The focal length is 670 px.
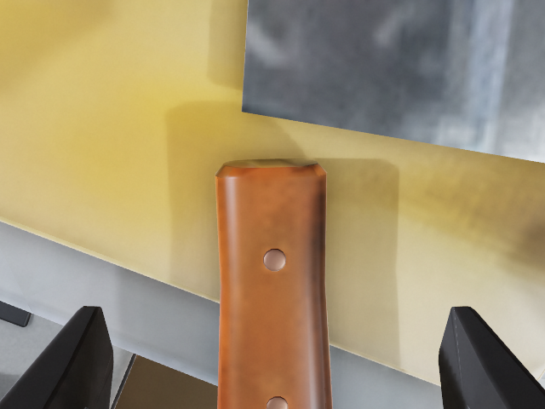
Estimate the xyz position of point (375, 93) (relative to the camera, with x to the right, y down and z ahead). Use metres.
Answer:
(0.025, -0.027, 0.165)

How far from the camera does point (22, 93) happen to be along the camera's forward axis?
169mm

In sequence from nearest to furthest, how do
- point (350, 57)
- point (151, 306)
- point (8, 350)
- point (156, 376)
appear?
point (350, 57), point (151, 306), point (8, 350), point (156, 376)

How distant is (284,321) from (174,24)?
0.08 m

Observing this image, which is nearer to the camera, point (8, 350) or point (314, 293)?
point (314, 293)

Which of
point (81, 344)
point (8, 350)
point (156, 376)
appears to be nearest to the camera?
point (81, 344)

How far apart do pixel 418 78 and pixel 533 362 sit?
0.290ft

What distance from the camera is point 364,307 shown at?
0.606ft

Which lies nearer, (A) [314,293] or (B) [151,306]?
(A) [314,293]

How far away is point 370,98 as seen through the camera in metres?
0.17

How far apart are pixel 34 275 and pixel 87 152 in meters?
0.05

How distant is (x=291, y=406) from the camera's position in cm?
16.8

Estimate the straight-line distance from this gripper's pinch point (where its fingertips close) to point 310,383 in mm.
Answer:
65

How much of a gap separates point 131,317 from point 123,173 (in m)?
0.05

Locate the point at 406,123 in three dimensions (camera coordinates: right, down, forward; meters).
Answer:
(0.034, -0.020, 0.168)

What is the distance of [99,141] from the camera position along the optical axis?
17.2cm

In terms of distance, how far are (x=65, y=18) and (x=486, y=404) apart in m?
0.13

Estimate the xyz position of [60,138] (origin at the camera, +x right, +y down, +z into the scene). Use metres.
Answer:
(-0.054, -0.017, 0.172)

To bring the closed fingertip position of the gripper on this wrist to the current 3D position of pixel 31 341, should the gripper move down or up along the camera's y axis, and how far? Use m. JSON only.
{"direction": "down", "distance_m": 0.155}

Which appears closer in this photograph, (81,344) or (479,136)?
(81,344)

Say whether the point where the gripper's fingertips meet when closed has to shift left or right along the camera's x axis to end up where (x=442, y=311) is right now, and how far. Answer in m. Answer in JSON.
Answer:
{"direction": "right", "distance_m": 0.047}

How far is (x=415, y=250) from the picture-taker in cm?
18.2

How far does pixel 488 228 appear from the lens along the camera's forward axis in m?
0.18

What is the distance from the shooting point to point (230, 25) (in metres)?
0.17

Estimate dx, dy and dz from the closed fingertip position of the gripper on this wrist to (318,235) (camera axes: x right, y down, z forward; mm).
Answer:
(10, -13, 53)

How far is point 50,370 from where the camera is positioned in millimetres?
88

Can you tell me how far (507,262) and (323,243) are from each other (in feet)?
0.18
